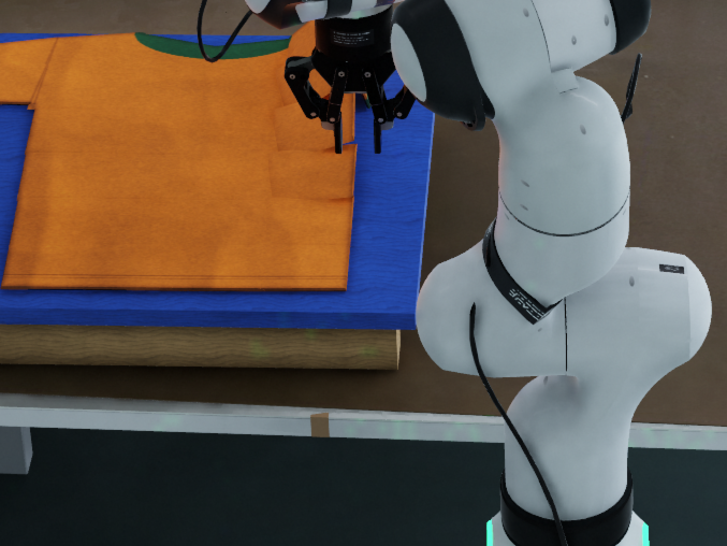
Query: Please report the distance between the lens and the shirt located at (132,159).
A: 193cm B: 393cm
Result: B: 393cm
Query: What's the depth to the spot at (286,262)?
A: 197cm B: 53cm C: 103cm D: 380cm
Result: D: 380cm
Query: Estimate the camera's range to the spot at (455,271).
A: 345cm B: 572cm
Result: A: 345cm
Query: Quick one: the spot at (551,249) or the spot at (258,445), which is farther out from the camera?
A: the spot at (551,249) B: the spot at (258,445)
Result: B: the spot at (258,445)
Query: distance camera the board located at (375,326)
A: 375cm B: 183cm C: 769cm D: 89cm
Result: A: 375cm
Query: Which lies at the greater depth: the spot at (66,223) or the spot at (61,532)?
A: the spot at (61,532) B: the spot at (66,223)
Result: A: the spot at (61,532)
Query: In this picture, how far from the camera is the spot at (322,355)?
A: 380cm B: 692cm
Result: A: 380cm
